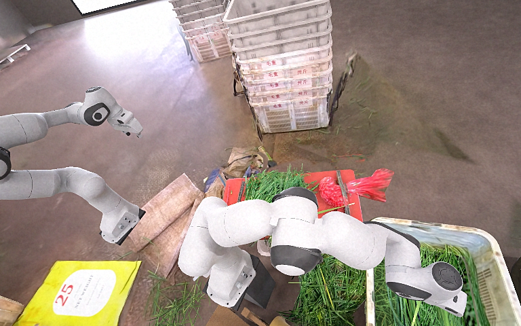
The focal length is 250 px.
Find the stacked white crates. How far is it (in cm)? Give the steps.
Position in the image: (283, 115)
Endpoints: (258, 117), (329, 105)
Size in pixels = √((329 - 258)² + (117 - 105)²) = 72 px
Actual size ≈ 56.2 cm
Depth = focal length × actual size / size in pixels = 250 × 56.2 / 72 = 195.1 cm
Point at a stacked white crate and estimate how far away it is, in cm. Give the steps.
Position in the image: (268, 46)
Endpoints: (237, 54), (332, 30)
Size in pixels = √((332 - 237)² + (54 - 30)²) = 98 px
Actual size ≈ 59.5 cm
Depth = focal length × actual size / size in pixels = 250 × 59.5 / 98 = 151.8 cm
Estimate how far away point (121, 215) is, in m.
1.26
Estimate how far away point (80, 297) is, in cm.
158.3
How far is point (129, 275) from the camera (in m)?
1.59
